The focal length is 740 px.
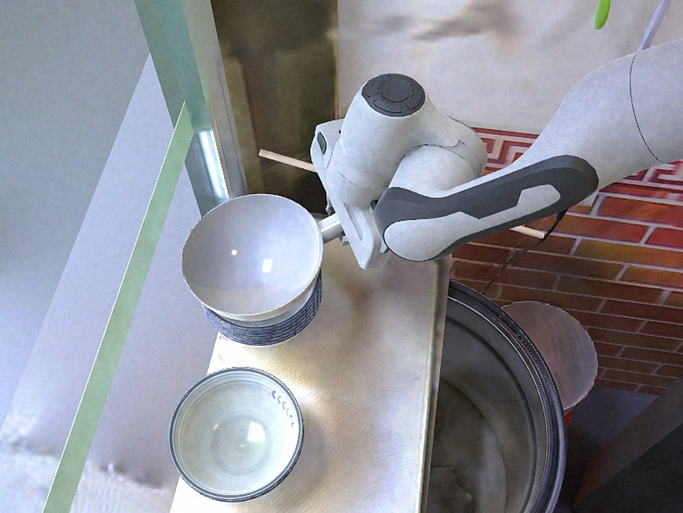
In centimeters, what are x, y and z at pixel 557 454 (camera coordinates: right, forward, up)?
(33.0, 112.5, -30.3)

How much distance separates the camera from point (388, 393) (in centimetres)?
113.9

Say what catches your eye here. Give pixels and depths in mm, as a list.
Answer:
- large ladle [270, 258]: 1139 mm
- black power cord [559, 216]: 1242 mm

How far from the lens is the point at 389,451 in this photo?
109.4 cm

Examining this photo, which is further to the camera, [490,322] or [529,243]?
[529,243]

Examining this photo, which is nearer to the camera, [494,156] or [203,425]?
[203,425]

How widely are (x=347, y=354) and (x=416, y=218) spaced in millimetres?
432

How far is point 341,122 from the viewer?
0.982 meters

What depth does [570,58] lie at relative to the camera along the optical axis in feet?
3.322

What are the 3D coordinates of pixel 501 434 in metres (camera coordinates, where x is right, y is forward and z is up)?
(0.314, 1.447, -0.349)

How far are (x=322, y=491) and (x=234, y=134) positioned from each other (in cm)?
59.2

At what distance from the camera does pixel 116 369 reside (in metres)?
0.921

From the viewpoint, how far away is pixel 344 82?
1122mm

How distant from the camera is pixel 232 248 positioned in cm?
113.4

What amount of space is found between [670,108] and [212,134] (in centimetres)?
67.9

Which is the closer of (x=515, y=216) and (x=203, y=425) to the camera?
(x=515, y=216)

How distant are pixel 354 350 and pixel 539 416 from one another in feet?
1.048

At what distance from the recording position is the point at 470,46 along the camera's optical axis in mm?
1023
